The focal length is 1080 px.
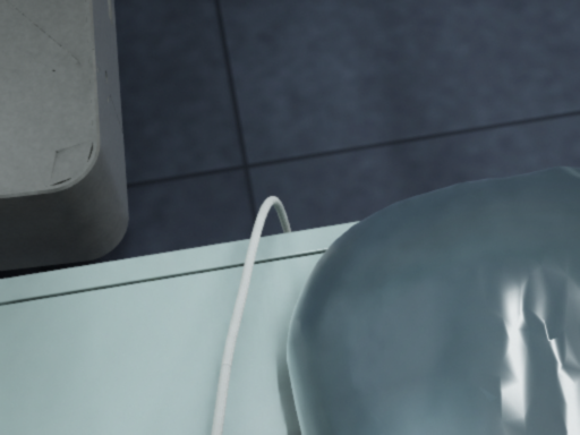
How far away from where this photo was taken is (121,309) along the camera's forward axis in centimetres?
42.4

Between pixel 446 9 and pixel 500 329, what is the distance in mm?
1131

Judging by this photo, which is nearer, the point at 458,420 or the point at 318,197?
the point at 458,420

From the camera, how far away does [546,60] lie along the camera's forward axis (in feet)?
4.471

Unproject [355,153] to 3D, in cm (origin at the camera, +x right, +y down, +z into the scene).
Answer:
(7.9, -7.8, 131.6)

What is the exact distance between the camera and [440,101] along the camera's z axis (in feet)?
4.403

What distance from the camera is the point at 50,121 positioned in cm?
104.7

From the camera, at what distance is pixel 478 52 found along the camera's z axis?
1368 mm

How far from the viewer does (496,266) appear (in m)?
0.319

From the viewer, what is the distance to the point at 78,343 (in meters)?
0.419

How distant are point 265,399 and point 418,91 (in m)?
0.980

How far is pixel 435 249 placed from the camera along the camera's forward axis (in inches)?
12.96

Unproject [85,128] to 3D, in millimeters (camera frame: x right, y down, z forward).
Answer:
(-198, -86, 1044)

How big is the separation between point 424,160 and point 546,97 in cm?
17.8

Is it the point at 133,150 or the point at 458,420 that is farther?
the point at 133,150

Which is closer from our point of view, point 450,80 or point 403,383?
point 403,383

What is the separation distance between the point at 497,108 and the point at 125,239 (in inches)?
19.05
